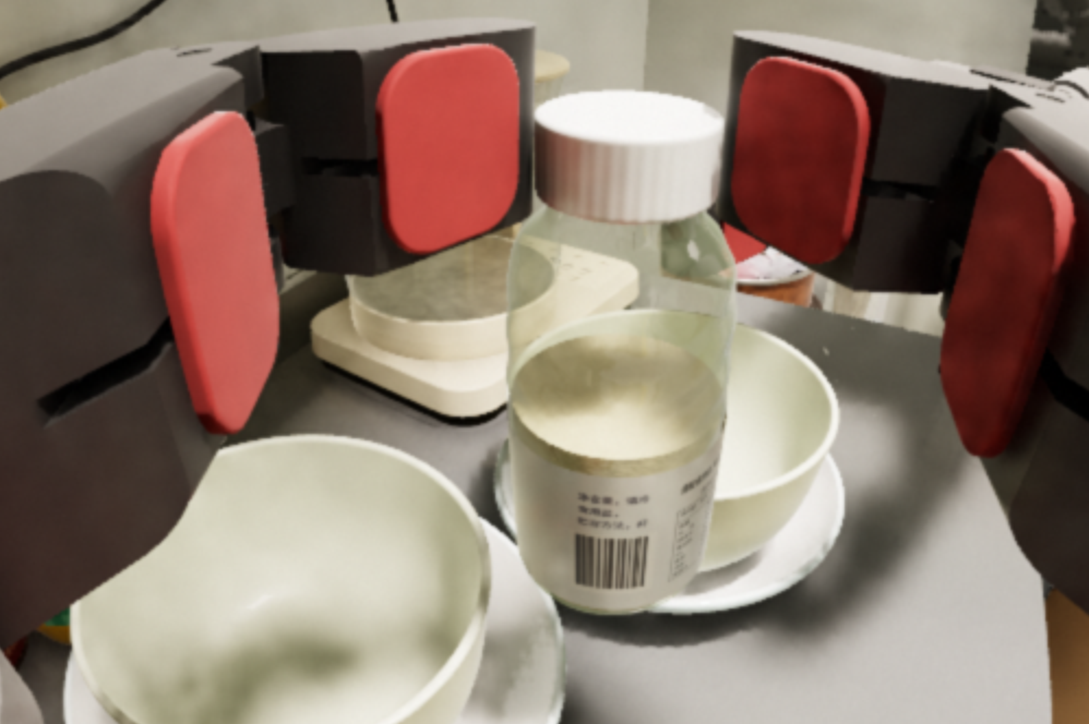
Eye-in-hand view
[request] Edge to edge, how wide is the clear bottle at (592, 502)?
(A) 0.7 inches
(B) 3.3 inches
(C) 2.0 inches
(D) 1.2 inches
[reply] C
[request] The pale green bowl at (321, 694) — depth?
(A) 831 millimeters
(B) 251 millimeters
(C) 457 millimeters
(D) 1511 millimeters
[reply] B
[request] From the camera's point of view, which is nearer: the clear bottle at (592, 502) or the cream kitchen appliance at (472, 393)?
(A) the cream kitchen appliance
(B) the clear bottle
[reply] B
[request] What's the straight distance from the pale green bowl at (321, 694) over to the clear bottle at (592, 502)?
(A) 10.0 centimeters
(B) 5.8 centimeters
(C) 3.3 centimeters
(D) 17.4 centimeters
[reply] D
